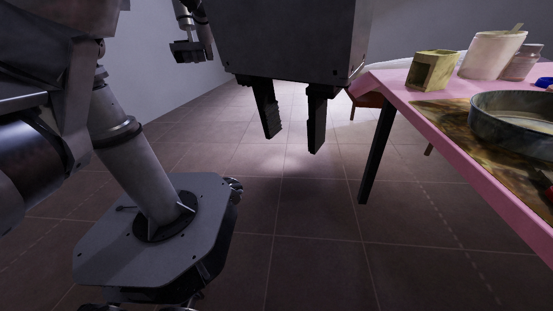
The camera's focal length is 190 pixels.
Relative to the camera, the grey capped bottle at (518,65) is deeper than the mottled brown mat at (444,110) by 0.100 m.
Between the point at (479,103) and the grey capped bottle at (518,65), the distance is 0.351 m.
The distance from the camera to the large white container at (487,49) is 0.556 m.
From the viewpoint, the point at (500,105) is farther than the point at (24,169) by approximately 0.308 m.
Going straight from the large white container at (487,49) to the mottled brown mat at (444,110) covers 0.323 m.
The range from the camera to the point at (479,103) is 0.396 m.
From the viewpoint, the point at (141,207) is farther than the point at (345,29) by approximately 0.538 m.
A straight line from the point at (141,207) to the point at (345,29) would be 0.793 m long.
